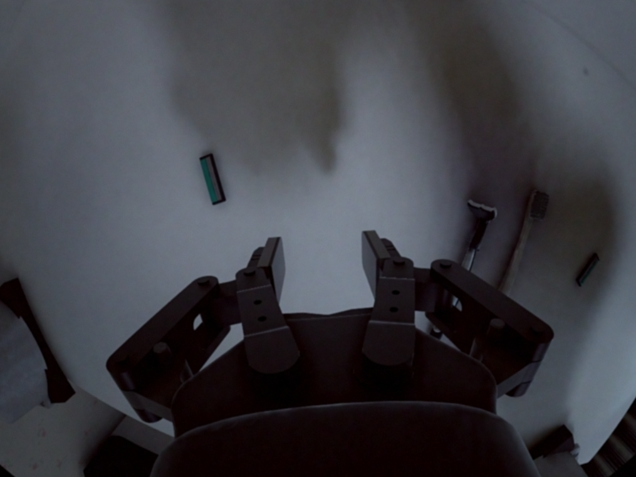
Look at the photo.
Question: Report the depth value at the toothbrush located at (532,210).
Answer: Approximately 20.1 centimetres

Question: camera to pixel (12,212) distance pls
Answer: Approximately 22.8 centimetres

Question: distance camera the razor handle located at (475,241)
Answer: Approximately 20.7 centimetres

Question: Give the depth of the blade cartridge located at (207,160) relative to the camera.
Answer: Approximately 20.9 centimetres

Question: Could you tell me how far apart the razor handle located at (475,241) and the toothbrush located at (532,210) really are?
Answer: Approximately 6.2 centimetres

Question: Which is farther from the spot the photo was taken from, pixel (313,351) or pixel (276,41)?
Answer: Pixel (276,41)

